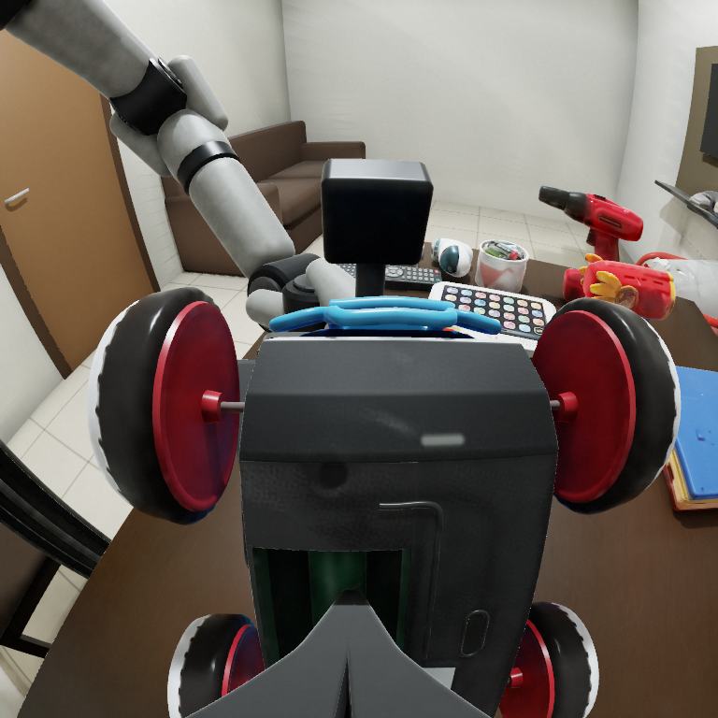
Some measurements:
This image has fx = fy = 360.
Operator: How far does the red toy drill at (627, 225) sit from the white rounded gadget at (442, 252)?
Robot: About 0.303 m, straight-line.
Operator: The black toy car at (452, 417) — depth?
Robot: Depth: 0.062 m.
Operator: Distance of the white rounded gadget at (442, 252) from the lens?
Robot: The white rounded gadget at (442, 252) sits about 0.570 m away.
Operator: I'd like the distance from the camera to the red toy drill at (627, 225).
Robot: I'd estimate 0.404 m.
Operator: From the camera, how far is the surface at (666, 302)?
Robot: About 0.339 m.
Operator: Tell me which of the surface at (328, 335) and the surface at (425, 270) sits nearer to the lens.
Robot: Looks like the surface at (328, 335).
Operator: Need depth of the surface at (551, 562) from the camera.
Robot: The camera is 0.244 m from the surface at (551, 562).
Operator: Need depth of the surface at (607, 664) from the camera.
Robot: About 0.165 m.
